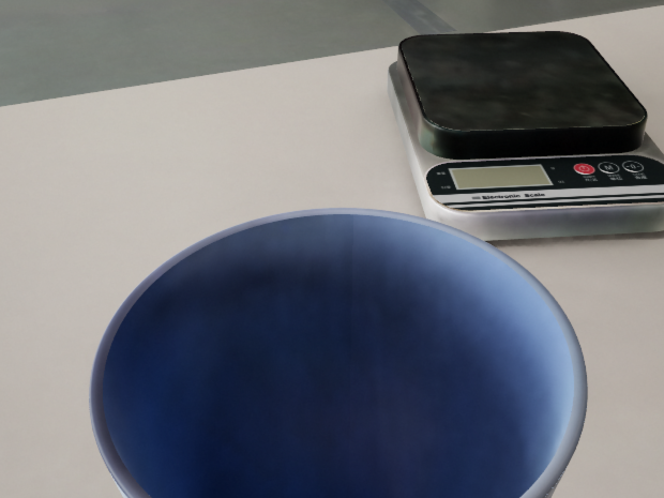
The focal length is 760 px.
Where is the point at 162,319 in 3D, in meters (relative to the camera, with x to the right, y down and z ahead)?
(-0.033, 0.014, 0.148)

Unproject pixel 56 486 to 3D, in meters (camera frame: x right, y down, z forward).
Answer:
(-0.107, 0.092, 0.297)

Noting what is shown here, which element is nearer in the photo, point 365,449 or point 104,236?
point 365,449

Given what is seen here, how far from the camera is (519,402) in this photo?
0.149 metres

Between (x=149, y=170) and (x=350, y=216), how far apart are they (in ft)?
1.116

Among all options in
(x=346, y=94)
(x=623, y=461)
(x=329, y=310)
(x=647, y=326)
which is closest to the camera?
(x=329, y=310)

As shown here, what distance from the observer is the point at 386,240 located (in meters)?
0.162

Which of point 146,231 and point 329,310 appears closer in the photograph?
point 329,310

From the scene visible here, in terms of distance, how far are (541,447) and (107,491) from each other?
0.210 meters

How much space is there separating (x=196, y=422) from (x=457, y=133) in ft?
1.009

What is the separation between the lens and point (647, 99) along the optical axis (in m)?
0.547

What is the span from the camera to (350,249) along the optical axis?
0.164m

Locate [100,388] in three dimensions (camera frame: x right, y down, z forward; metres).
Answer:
(-0.037, 0.022, 0.123)

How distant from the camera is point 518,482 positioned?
5.79 inches

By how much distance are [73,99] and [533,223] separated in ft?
1.130

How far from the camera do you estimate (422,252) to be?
16.0cm

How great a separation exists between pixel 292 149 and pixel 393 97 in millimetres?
82

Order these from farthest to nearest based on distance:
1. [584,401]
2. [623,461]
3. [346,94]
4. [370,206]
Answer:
[346,94], [370,206], [623,461], [584,401]

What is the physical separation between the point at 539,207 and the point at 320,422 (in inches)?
9.97

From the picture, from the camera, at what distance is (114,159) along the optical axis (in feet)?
1.601

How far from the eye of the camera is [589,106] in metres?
0.457

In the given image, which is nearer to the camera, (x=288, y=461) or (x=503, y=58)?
(x=288, y=461)

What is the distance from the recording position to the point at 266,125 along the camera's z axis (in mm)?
521
